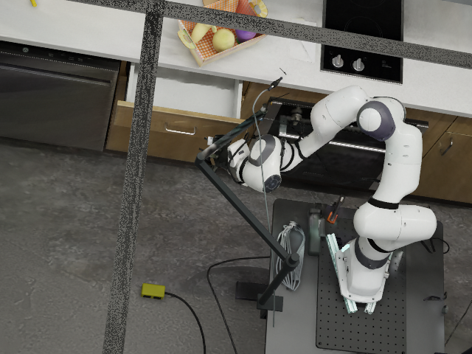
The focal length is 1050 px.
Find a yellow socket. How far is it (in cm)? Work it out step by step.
Location: (151, 291)
Edges: (140, 289), (164, 292)
Size in the image = √((164 − 140)² + (292 − 289)²) = 24 px
Actual size ≈ 9.2 cm
Depth = focal length × actual size / size in the image = 1050 × 9.2 / 24 = 402.5 cm
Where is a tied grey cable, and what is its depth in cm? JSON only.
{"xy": [296, 276], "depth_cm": 346.1}
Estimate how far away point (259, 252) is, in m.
4.282
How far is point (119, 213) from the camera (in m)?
4.232
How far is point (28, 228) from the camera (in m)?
4.133
